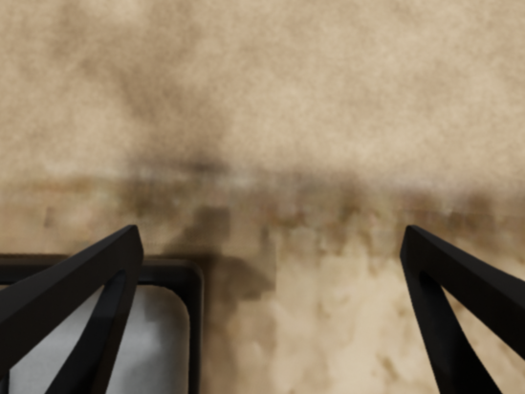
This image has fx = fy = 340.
For the fingertips to be even with pixel (169,311), the arm must advance 11 cm.
Centering the claw on pixel (170,351) means moving it 8 cm to the left and 21 cm down.
Along the tool axis, pixel (170,351) sits beyond the tool tip by 9 cm.
Viewed through the wrist-mounted camera, pixel (169,311) is displaced vertically from the gripper's boresight by 19 cm down.
